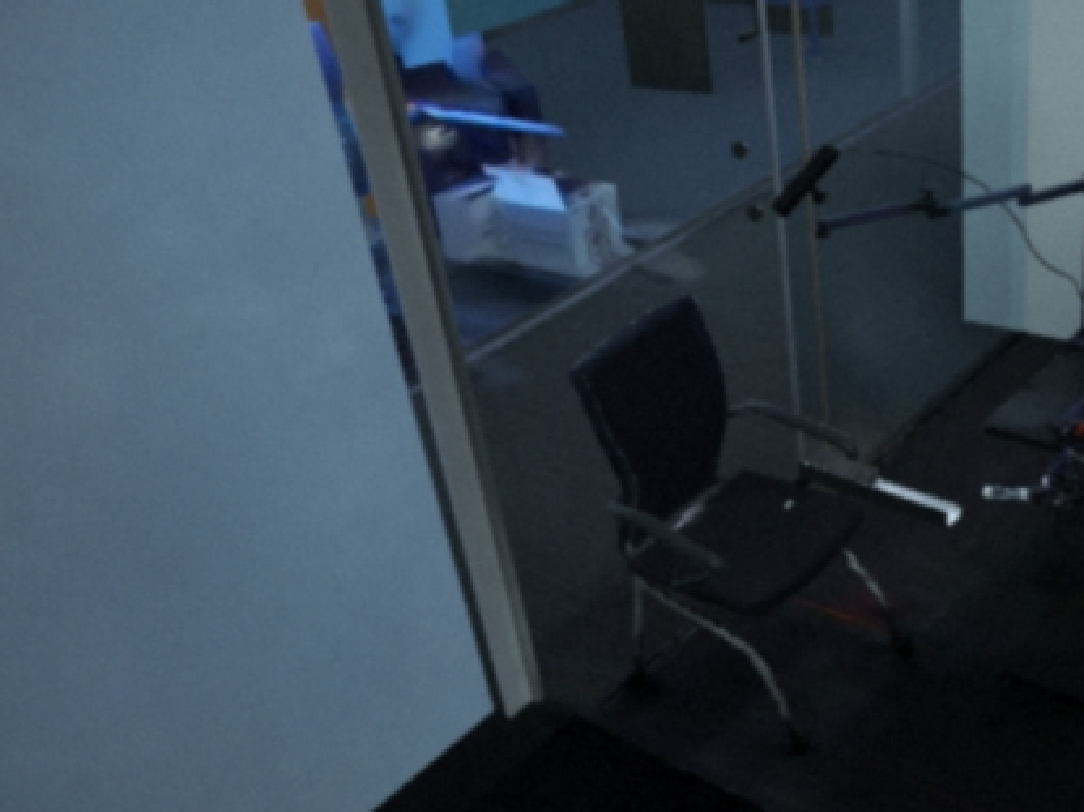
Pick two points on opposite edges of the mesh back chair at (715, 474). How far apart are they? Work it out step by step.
Actual span ~ 112.5 cm
Opposite edges: (666, 303), (796, 754)
Apparent span = sqrt((796 - 666)**2 + (754 - 303)**2) = 469 px
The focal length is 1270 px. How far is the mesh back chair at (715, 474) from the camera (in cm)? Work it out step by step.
Distance = focal length * actual span / apparent span = 1270 * 112.5 / 469 = 304.6 cm
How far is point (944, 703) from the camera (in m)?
3.10
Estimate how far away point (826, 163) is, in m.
2.52
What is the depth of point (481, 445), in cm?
288.5
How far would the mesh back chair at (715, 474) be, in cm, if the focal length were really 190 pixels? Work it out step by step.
Distance = focal length * actual span / apparent span = 190 * 112.5 / 469 = 45.6 cm
